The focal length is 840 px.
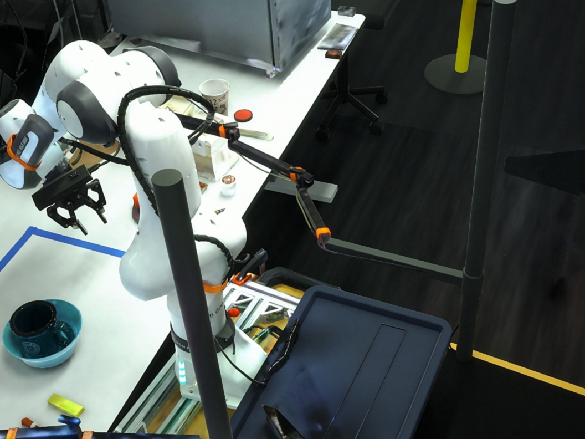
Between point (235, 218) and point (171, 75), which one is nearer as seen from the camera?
point (171, 75)

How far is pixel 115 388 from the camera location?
1811 mm

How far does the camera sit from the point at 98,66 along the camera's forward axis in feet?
4.57

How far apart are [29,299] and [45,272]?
0.296ft

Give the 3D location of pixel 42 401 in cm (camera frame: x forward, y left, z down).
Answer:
(179.5, 53.6, 39.1)

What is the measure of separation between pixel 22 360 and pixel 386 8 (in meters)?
1.98

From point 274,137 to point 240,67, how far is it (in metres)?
0.40

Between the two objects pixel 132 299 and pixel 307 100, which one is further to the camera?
pixel 307 100

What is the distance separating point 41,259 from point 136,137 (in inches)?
34.43

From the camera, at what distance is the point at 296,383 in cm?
155.8

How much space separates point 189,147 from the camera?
1.42 m

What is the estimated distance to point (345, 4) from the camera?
127.16 inches

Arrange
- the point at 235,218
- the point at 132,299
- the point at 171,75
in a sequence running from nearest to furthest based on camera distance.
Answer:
the point at 171,75 < the point at 235,218 < the point at 132,299

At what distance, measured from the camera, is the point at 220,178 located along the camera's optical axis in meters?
2.31

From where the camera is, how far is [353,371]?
5.150 feet

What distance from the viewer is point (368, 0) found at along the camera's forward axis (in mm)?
3246

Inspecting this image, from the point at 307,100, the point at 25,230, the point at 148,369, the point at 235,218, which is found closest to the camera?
the point at 235,218

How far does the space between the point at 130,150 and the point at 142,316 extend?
26.78 inches

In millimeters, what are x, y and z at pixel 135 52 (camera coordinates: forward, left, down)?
(1423, 267, -284)

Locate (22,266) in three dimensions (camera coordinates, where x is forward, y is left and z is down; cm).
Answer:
(210.3, 68.0, 11.8)

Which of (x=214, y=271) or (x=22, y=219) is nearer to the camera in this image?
(x=214, y=271)

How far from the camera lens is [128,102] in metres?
1.34

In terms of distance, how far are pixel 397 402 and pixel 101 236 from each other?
98.7 centimetres
